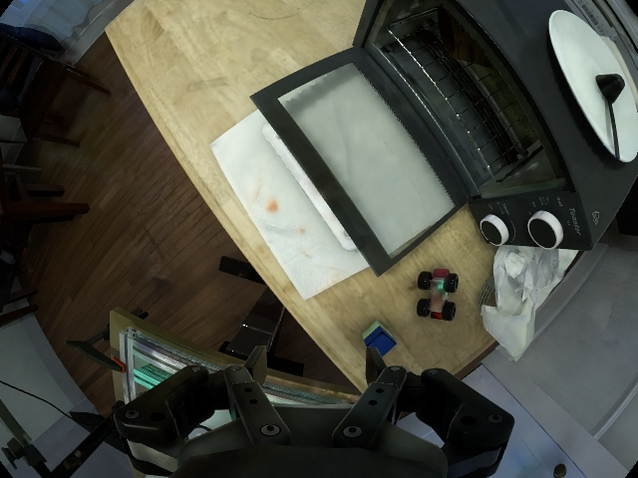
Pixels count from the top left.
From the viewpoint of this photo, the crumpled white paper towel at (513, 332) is 0.336 metres away.
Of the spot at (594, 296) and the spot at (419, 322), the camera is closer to the spot at (419, 322).
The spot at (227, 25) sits 0.336 metres from the camera.
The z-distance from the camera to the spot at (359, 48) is 0.312 metres.
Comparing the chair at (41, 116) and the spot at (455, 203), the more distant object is the chair at (41, 116).
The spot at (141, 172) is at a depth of 1.252 metres.
